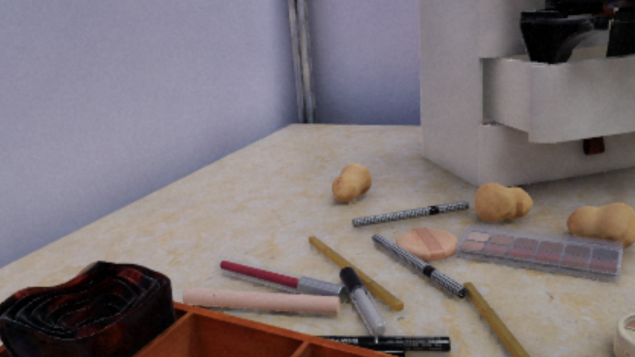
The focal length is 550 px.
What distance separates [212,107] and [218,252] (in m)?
0.386

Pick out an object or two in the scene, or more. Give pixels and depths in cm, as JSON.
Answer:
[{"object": "eyeshadow palette", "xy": [567, 250], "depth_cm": 47.1}, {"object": "dark rolled fabric", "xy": [41, 331], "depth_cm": 29.0}, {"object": "pink makeup puff", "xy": [433, 243], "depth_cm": 51.0}, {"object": "pink tube", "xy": [334, 301], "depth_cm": 42.1}]

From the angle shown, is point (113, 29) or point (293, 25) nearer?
point (113, 29)

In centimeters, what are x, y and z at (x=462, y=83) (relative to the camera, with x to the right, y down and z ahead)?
(17.6, -11.6, 67.1)

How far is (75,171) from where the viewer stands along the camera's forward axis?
0.638 meters

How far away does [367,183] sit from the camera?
664 millimetres

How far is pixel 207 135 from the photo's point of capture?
874mm

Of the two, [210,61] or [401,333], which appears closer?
[401,333]

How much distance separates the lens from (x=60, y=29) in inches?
23.90

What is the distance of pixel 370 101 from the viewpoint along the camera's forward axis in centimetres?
110.6

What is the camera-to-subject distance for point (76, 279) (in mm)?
357

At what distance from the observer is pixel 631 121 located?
560mm

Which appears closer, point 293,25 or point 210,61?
point 210,61

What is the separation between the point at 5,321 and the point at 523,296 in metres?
0.357

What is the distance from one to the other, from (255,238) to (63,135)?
0.256 m

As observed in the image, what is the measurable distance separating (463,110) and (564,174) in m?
0.144

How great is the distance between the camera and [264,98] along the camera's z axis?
3.384 ft

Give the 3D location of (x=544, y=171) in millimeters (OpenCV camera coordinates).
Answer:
(273, -8, 668)
